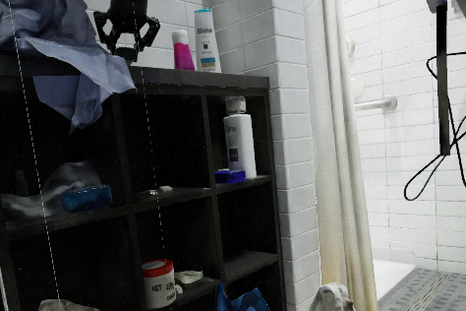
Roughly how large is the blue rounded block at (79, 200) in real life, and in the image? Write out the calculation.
Actual size ≈ 9.9 cm
Endpoints: (61, 204), (111, 194)
Apparent size = sqrt((111 - 61)^2 + (204 - 194)^2) = 51 px
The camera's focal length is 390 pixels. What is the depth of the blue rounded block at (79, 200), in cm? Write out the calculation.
Distance from the camera = focal length * actual size / apparent size = 390 * 9.9 / 51 = 75.7 cm
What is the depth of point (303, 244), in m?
1.23
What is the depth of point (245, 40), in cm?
118.2
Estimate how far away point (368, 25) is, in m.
1.96
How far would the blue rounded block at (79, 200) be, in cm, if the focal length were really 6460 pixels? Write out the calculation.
Distance from the camera = focal length * actual size / apparent size = 6460 * 9.9 / 51 = 1254.0 cm
